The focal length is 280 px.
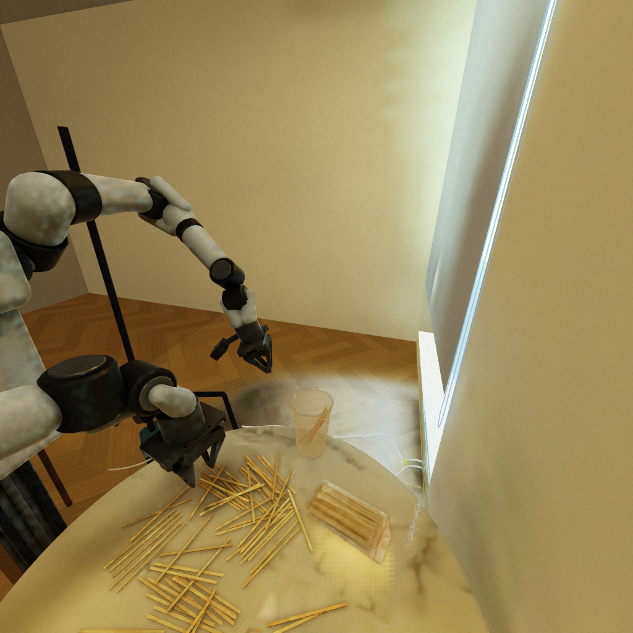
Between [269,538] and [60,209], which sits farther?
[269,538]

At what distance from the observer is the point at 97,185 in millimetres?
530

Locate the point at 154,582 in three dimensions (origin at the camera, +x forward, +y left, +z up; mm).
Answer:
(496, 284, -465)

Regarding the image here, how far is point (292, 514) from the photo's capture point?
0.604m

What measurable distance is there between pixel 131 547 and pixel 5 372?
1.287 ft

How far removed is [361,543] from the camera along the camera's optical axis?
0.551 meters

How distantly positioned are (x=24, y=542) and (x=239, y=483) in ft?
1.582

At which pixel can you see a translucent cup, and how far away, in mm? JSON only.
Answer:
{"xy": [314, 434], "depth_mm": 687}

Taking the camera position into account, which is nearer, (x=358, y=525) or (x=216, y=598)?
(x=216, y=598)

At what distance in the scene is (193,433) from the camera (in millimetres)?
390

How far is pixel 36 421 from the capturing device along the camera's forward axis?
24.6 cm

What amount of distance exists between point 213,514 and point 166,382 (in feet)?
1.408

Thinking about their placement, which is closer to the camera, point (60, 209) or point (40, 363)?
point (60, 209)

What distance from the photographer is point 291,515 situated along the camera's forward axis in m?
0.601

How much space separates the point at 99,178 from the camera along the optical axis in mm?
545

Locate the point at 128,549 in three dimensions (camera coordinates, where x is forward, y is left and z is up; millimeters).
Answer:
(541, 358, -444)

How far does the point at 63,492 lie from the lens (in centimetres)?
127.5

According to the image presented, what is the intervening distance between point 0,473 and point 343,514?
0.620 metres
